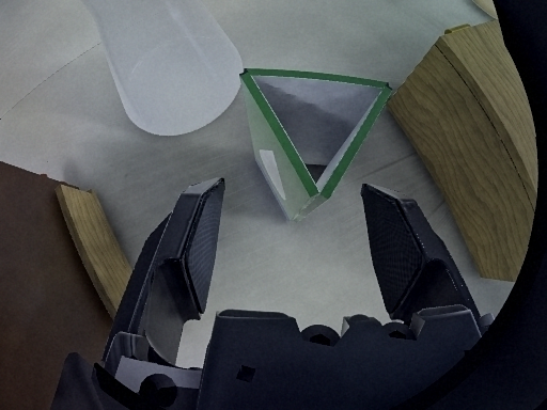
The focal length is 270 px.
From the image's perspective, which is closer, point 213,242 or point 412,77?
point 213,242

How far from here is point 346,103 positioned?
8.7 centimetres

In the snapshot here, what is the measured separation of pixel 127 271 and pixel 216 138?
0.10 m

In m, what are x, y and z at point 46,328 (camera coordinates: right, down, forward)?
(-0.088, 0.048, 0.071)

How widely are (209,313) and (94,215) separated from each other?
9.5 centimetres

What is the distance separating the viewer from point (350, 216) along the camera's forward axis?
0.16 meters

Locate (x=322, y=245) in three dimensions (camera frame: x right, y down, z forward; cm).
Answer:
(2.9, 2.4, 15.9)

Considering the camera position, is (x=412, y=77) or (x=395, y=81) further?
(x=395, y=81)

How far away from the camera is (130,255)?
157mm

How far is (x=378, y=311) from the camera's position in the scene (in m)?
0.15

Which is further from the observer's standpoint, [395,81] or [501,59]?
[395,81]

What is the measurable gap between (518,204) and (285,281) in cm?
13.8

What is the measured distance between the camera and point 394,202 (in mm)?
78

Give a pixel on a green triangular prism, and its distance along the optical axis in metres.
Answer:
[323,124], 0.107 metres

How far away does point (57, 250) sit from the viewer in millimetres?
104

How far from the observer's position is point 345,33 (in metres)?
0.18

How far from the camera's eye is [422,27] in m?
0.18

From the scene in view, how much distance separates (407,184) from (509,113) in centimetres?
8.4
